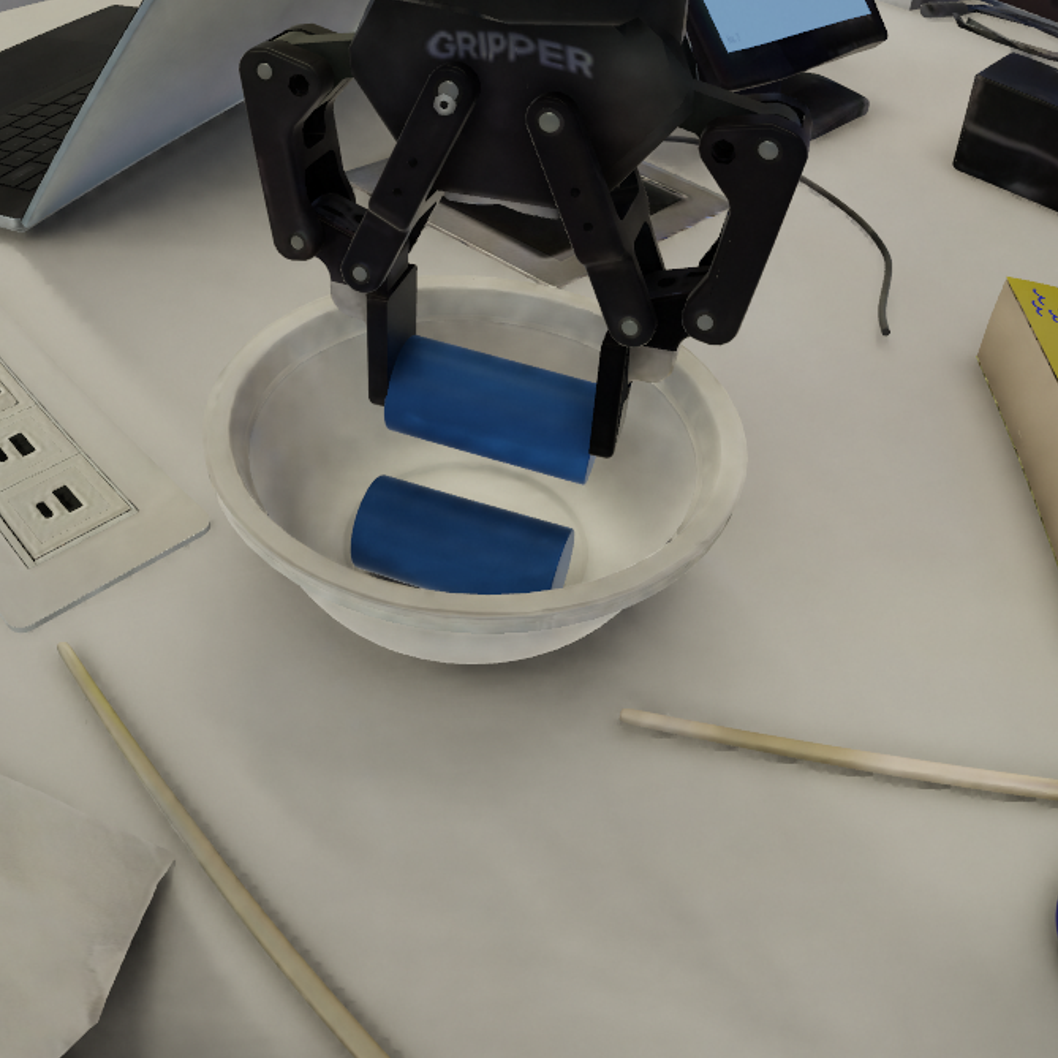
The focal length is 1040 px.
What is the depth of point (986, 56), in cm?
96.1
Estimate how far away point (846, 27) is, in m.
0.687
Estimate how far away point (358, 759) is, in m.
0.267
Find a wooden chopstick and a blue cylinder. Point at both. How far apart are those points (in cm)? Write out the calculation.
Wooden chopstick: pixel (272, 937), depth ≈ 21.7 cm
Blue cylinder: pixel (459, 416), depth ≈ 28.9 cm
Gap in the image plane ≈ 12.8 cm
Depth gap = 28.9 - 21.7 = 7.2 cm
Total distance = √(gap in the image plane² + depth gap²) = √(12.8² + 7.2²) = 14.7 cm
